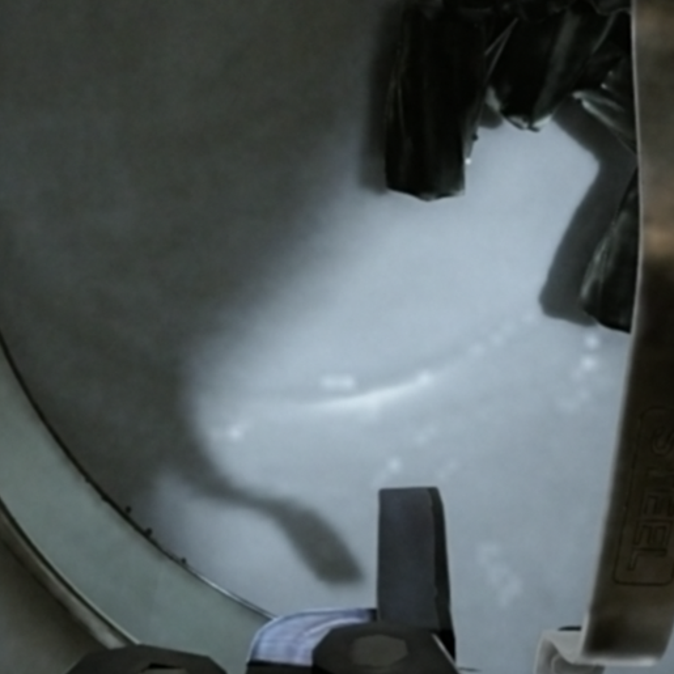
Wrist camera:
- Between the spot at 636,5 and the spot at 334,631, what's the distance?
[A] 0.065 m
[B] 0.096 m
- B
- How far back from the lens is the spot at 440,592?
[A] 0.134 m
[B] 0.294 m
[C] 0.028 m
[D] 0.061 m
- A
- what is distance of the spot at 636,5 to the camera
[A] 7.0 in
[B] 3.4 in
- A
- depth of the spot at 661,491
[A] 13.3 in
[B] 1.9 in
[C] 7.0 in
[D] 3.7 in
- C
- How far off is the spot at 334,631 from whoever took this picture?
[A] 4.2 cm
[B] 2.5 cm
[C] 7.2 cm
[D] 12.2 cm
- D
